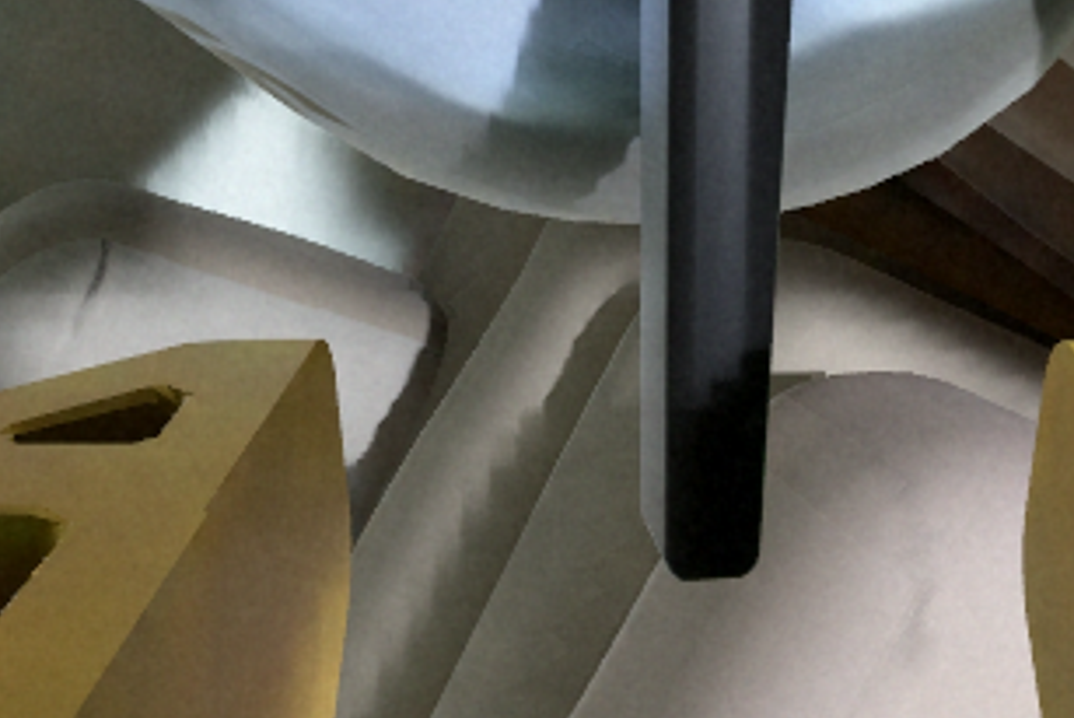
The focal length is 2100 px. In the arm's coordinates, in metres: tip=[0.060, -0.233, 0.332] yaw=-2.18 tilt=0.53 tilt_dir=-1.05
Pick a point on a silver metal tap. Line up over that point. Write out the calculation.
Silver metal tap: at (711, 520)
Going straight down, the gripper lands at: (226, 30)
Offset right in the image ≈ 0.007 m
Offset up in the image ≈ -0.010 m
Image right, in the arm's axes = (cos(yaw), sin(yaw)) = (cos(-2.18), sin(-2.18)) = (-0.572, -0.820)
Image up, in the arm's axes = (-sin(yaw), cos(yaw)) = (0.820, -0.572)
Move = offset right * image right + offset up * image up = 0.007 * (-0.572, -0.820) + (-0.010) * (0.820, -0.572) = (-0.012, 0.000) m
New position = tip + move = (0.060, -0.233) + (-0.012, 0.000) = (0.048, -0.233) m
Distance to move = sqrt((-0.012)^2 + 0.000^2) = 0.012 m
Lined up to begin with (within 0.02 m)? 0.012 < 0.02, so yes
